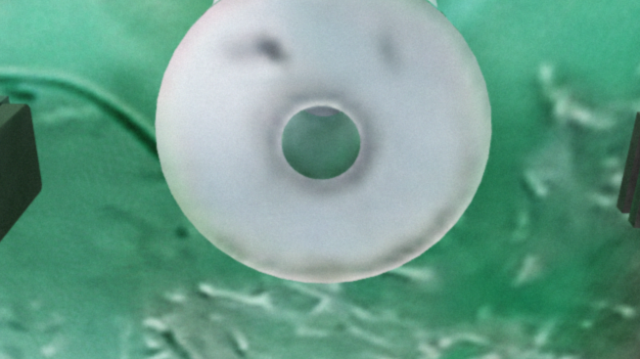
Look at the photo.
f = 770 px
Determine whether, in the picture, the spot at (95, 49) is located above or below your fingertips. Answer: Above
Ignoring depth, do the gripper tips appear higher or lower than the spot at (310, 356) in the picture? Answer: Higher
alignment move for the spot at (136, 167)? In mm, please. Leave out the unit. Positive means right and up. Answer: (-38, -25)
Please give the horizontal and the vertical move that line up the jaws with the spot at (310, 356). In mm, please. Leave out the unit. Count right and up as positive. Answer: (-1, -72)
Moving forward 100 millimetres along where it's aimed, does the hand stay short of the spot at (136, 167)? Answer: No
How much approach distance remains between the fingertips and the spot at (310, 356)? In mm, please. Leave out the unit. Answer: 57
